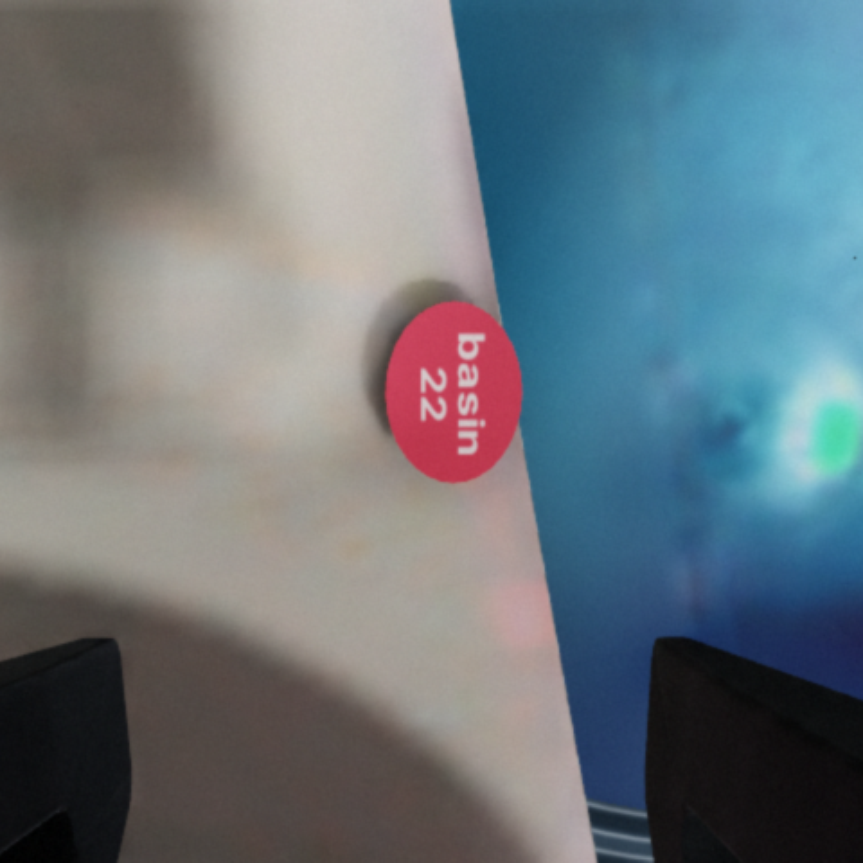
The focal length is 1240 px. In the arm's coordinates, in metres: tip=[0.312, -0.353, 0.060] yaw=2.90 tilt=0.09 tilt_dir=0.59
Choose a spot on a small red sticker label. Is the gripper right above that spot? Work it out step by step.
Small red sticker label: at (430, 371)
Going straight down, the gripper lands at: (442, 394)
Error right in the image ≈ -0.002 m
Error up in the image ≈ 0.003 m
Image right, in the arm's axes = (cos(yaw), sin(yaw)) = (cos(2.90), sin(2.90)) = (-0.971, 0.239)
Image up, in the arm's axes = (-sin(yaw), cos(yaw)) = (-0.239, -0.971)
Move = error right × image right + error up × image up = -0.002 × (-0.971, 0.239) + 0.003 × (-0.239, -0.971) = (0.001, -0.003) m
New position = tip + move = (0.312, -0.353) + (0.001, -0.003) = (0.313, -0.356) m
Distance to move = √(0.001² + (-0.003)²) = 0.003 m
Lined up (within 0.02 m)? 0.003 < 0.02, so yes
